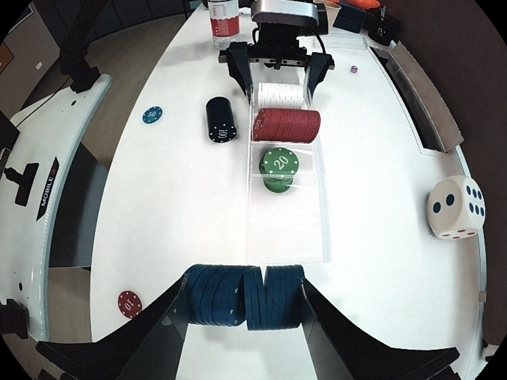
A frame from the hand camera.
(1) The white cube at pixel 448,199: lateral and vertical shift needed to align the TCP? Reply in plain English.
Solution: Along its own axes, the gripper should go toward the white cube at pixel 448,199 by 288 mm right and 1 mm up.
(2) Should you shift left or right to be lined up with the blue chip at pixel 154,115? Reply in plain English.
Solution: Relative to the end effector, the blue chip at pixel 154,115 falls on the left.
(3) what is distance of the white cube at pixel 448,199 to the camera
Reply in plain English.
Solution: The distance from the camera to the white cube at pixel 448,199 is 193 mm.
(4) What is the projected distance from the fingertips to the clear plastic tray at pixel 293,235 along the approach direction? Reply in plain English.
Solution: The clear plastic tray at pixel 293,235 lies ahead of the gripper tips, along the gripper axis, by 79 mm.
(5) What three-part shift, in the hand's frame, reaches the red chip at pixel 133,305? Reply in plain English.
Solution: The hand-frame displacement from the fingertips to the red chip at pixel 133,305 is 149 mm left, 125 mm down and 56 mm forward.
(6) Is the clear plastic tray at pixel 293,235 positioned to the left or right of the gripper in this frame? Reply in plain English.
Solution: With respect to the fingers, the clear plastic tray at pixel 293,235 is located on the right.
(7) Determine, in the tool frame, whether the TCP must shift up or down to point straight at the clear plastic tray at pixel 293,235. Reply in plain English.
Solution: For pointing at the clear plastic tray at pixel 293,235, the required vertical shift in the gripper frame is down.
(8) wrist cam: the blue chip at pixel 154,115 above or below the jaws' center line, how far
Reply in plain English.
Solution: Relative to where the jaws point in the wrist view, the blue chip at pixel 154,115 is 95 mm up.
